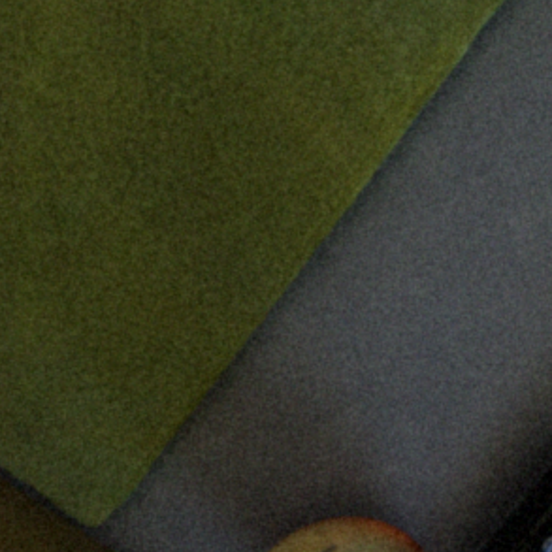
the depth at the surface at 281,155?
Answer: 12 cm.
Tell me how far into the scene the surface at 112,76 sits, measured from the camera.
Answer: 13 cm.
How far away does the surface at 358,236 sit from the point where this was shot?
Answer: 11 cm.
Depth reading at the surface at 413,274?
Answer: 11 cm.
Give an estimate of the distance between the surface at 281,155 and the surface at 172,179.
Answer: 4 cm.
